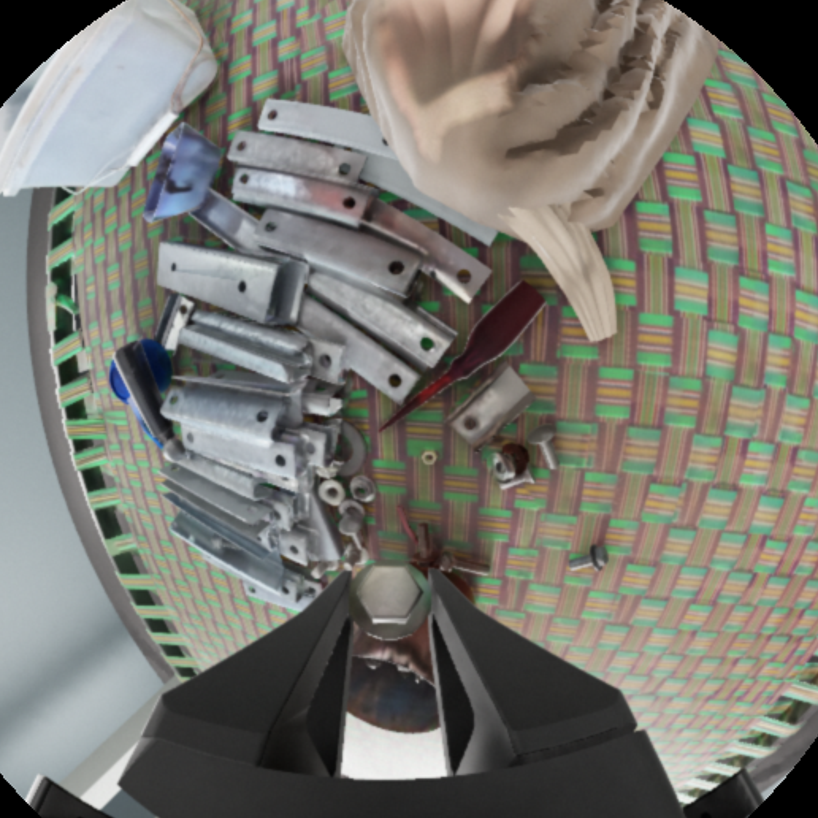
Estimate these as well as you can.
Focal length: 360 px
**Question:** How much left-right adjustment before the fingers are lined up with the bracket @ column 295, row 157, in cm?
**Answer:** Left 7.8 centimeters

**Question:** The dark red screwdriver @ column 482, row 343 is the target. How far do I shift sideways and vertically to align, in cm?
**Answer:** Right 6.5 centimeters / up 6.7 centimeters

**Question:** Does pointing the jaws straight at the bracket @ column 295, row 157 require an upward or a downward shift in the gripper camera image?
**Answer:** Up

